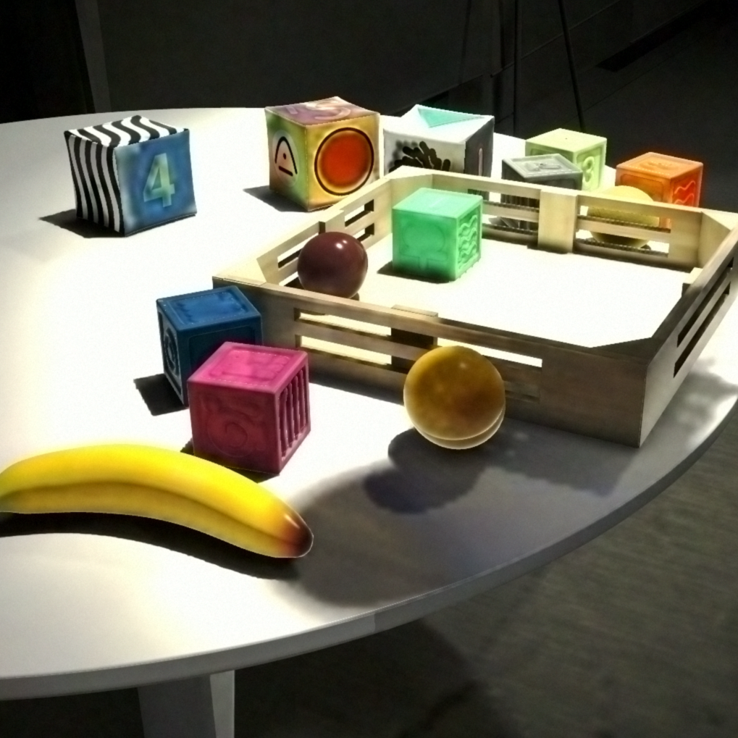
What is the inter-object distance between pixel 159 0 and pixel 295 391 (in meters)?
1.679

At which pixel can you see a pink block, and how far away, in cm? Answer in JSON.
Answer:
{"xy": [250, 421], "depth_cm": 63.2}

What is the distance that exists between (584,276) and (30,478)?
0.463 m

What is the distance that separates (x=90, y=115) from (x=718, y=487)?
121.2 centimetres

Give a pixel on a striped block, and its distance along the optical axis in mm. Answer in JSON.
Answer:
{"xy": [148, 186], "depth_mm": 991}

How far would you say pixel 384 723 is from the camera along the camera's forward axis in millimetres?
1479

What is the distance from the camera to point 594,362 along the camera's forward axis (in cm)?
65.3

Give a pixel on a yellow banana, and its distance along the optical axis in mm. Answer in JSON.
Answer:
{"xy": [200, 506], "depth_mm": 573}

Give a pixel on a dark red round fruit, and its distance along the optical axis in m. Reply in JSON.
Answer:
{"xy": [327, 258], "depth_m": 0.810}

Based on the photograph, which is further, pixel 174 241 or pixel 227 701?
pixel 227 701

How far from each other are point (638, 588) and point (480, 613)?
9.73 inches

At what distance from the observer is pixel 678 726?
1465 mm

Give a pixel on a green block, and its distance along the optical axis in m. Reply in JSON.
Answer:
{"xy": [449, 246], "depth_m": 0.862}

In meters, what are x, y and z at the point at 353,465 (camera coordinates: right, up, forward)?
(-0.009, -0.055, 0.651)

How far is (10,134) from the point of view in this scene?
130.0cm

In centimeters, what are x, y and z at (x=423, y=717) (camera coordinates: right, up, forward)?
(7.1, -45.3, 148.7)

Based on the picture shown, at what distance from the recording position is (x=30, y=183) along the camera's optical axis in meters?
1.134

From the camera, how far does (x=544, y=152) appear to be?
1037 mm

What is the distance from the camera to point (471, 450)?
66.3 centimetres

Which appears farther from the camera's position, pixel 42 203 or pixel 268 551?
pixel 42 203

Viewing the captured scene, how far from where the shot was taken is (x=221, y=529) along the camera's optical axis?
570 millimetres

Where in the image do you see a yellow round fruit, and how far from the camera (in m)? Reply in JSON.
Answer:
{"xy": [437, 403], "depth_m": 0.630}

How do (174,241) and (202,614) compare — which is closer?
(202,614)
